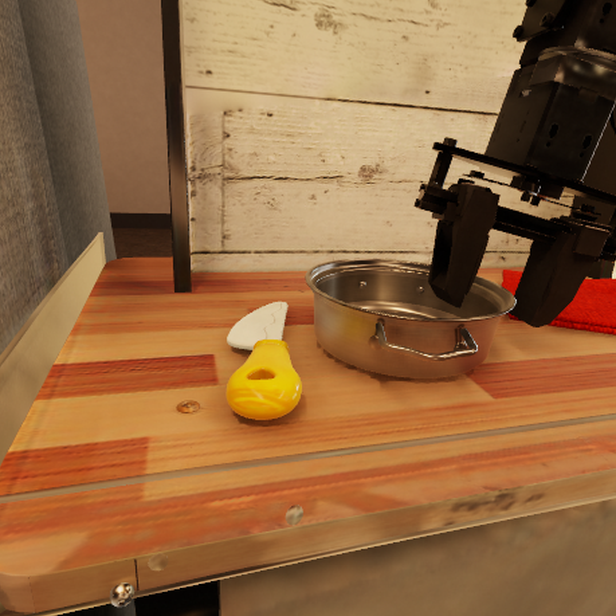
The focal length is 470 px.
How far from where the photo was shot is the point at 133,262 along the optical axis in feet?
1.162

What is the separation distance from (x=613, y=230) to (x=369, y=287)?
0.122 m

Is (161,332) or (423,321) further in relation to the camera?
(161,332)

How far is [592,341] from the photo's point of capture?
0.253m

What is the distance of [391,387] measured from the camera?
19.3 cm

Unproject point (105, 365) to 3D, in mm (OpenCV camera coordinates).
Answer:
(-84, 24, 199)

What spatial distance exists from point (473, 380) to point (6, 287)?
0.779ft

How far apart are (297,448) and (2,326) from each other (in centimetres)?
17.6

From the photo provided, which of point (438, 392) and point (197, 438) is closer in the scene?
point (197, 438)

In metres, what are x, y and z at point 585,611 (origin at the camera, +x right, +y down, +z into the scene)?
(0.104, 0.114, 0.175)

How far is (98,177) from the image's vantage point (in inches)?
25.43

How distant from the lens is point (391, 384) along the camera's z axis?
196mm

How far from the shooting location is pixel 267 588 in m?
0.147

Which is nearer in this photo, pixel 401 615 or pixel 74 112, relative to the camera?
pixel 401 615

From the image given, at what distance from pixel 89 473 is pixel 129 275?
0.673 feet

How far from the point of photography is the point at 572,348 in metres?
0.243

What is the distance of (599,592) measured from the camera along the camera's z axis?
172 mm
